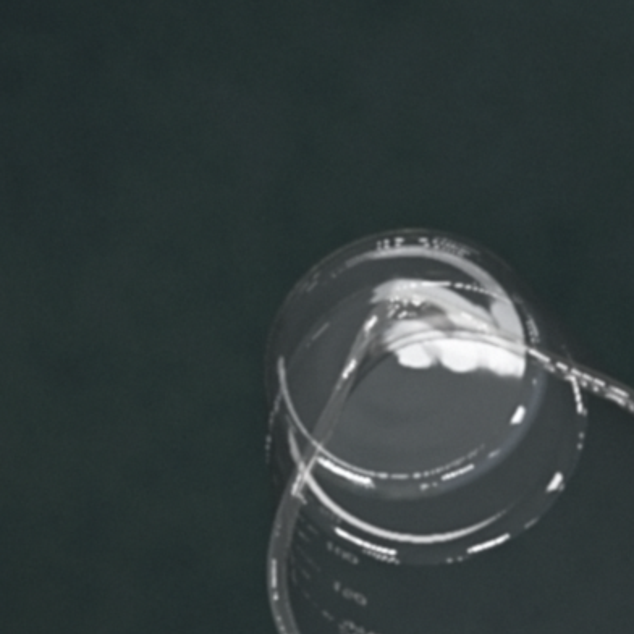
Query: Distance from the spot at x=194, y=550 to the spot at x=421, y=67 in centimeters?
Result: 12.2 cm
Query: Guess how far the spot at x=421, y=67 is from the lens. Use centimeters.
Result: 26.3 cm
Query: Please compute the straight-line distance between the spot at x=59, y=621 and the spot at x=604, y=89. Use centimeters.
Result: 17.5 cm
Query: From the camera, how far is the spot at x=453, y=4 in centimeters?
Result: 26.0 cm
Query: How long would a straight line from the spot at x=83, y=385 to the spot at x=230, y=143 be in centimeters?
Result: 6.4 cm
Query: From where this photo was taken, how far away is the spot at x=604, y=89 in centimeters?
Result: 26.8 cm
